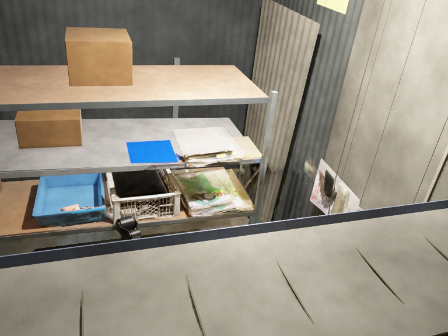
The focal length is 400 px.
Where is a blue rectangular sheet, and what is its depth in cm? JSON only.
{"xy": [146, 152], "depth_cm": 195.5}
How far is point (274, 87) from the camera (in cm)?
303.1
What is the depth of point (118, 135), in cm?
208.9
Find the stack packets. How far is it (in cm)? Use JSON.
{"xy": [219, 209], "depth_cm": 207.9}
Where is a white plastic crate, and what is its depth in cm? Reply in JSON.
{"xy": [177, 191], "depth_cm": 201.9}
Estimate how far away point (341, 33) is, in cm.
248.5
